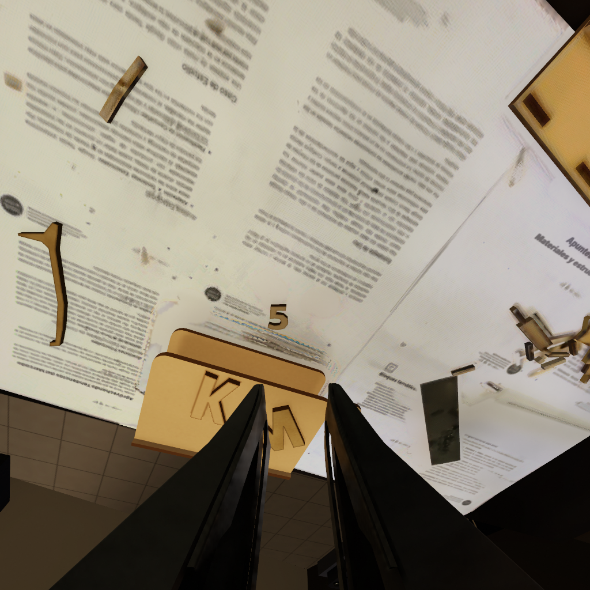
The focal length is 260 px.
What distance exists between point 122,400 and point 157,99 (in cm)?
17.9

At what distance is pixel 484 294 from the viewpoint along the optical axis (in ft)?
0.472

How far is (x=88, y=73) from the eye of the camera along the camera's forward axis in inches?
3.85

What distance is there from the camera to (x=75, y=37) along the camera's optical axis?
0.306 feet

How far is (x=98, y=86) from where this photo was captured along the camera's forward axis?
0.100 meters

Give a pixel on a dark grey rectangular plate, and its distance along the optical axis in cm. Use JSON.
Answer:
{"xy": [444, 428], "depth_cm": 19.5}

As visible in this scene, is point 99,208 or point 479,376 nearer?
point 99,208

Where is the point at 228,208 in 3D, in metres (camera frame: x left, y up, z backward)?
(0.031, 0.040, -0.121)

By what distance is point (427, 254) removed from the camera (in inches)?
5.23

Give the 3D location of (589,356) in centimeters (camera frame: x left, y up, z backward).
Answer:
(-18.4, -3.9, -16.1)

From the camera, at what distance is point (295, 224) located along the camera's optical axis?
4.91 inches

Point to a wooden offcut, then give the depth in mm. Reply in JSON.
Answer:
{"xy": [126, 82], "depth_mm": 97}

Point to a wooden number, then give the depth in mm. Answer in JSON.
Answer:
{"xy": [282, 317], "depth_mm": 146}

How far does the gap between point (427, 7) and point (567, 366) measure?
0.213 metres

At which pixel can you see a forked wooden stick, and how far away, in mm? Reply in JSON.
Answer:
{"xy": [54, 242], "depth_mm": 124}

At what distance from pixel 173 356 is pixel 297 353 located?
7.0cm

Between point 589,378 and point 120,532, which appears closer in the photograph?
point 120,532

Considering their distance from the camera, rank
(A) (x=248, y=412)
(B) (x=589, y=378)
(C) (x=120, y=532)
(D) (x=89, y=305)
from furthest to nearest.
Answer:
(B) (x=589, y=378) > (D) (x=89, y=305) > (A) (x=248, y=412) > (C) (x=120, y=532)

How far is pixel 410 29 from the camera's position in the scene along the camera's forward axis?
94 mm

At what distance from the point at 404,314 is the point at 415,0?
131 mm

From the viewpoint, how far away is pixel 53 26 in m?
0.092
